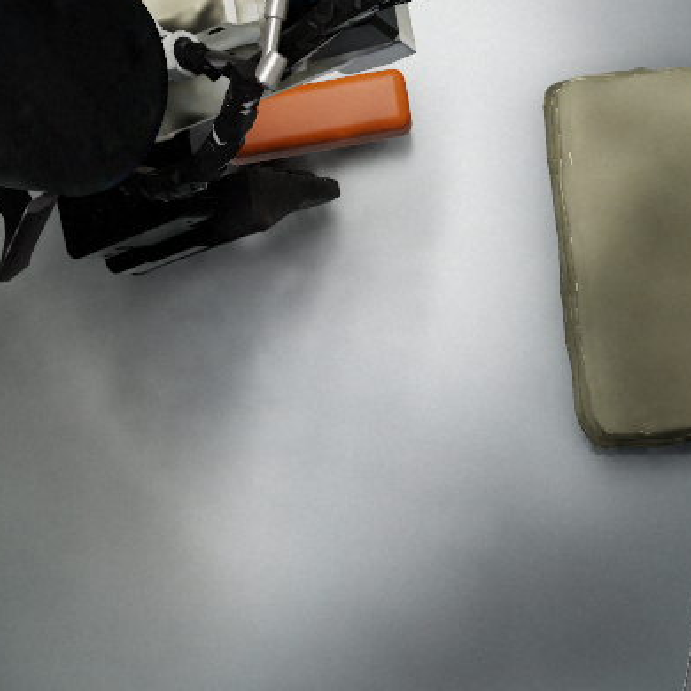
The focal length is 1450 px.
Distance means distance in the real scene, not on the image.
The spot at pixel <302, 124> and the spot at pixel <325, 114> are 1 centimetre apart.
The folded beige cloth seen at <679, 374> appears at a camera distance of 52 centimetres.
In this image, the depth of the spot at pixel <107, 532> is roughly 56 centimetres.
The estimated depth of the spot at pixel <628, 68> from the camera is 56 centimetres.
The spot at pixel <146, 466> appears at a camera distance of 56 centimetres.
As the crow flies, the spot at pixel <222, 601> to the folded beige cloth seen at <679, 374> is 19 centimetres.
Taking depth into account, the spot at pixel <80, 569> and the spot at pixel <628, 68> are 29 centimetres apart.
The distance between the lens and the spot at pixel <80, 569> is 56 centimetres.
